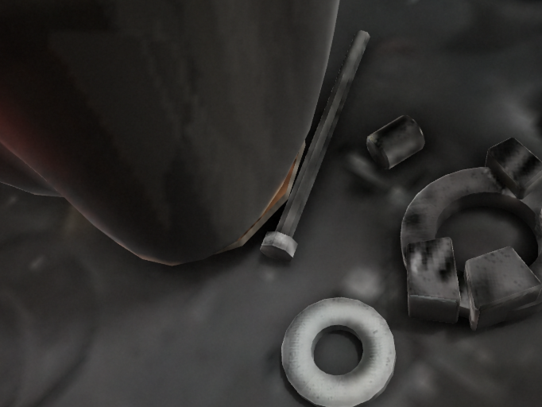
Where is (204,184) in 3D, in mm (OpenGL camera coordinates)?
(-14, 4, -120)

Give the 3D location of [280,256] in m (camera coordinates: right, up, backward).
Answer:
(0.003, -0.014, -0.149)

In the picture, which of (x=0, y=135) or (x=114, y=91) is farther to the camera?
(x=0, y=135)

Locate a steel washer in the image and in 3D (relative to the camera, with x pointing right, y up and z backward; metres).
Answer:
(322, 393), at (0.012, -0.044, -0.126)

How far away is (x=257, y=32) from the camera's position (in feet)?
0.32

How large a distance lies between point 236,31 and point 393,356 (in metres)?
0.08

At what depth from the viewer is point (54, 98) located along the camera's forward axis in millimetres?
96

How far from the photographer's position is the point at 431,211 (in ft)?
0.46

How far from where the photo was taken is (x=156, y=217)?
0.416ft

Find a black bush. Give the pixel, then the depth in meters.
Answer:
(388,153), 0.152 meters

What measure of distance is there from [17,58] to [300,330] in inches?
3.42

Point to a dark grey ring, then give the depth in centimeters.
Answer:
[490,284], 12.1 centimeters

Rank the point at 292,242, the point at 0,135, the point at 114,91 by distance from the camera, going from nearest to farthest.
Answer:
the point at 114,91, the point at 0,135, the point at 292,242

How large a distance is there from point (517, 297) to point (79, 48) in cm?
9.9

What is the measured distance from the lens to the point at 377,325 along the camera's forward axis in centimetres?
13.2

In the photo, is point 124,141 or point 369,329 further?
point 369,329

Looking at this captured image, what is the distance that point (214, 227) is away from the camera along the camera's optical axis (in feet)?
0.44

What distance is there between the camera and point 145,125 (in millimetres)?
102

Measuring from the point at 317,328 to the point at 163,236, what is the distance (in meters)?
0.04

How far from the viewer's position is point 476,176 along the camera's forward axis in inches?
5.67
